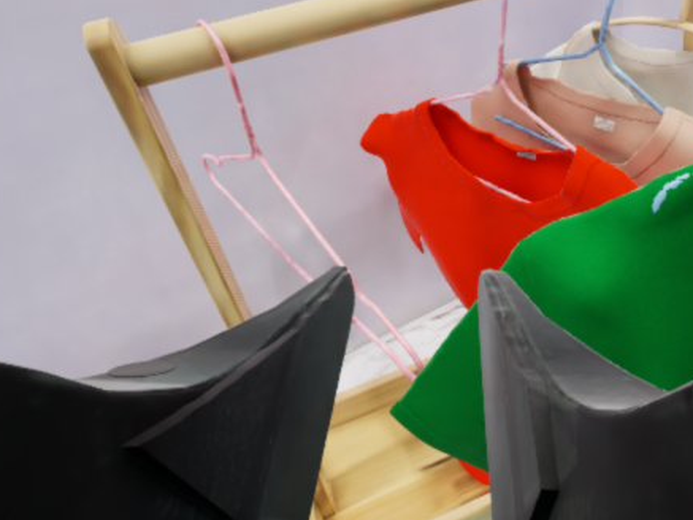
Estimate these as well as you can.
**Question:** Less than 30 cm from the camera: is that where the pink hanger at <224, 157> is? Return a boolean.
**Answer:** False

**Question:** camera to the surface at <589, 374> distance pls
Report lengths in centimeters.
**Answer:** 7.7 cm

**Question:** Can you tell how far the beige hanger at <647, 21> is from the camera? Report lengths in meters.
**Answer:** 0.471 m

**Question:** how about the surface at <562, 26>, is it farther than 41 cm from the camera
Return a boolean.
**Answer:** True

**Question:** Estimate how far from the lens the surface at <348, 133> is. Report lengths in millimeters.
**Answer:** 769 mm

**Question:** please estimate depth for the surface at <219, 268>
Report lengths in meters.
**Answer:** 0.488 m

